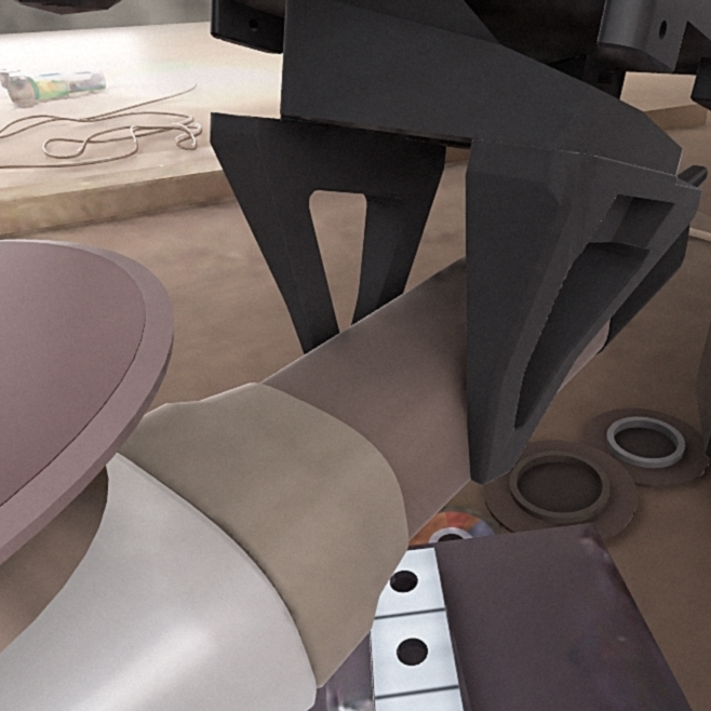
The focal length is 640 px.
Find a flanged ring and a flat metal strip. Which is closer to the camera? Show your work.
Flanged ring: at (631, 431), depth ≈ 51.4 cm
Flat metal strip: at (403, 618), depth ≈ 24.4 cm
Compare the depths: 24.4 < 51.4
Closer to the camera: flat metal strip
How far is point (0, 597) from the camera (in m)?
0.070
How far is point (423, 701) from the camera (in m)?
0.217
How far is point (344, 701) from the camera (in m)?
0.224
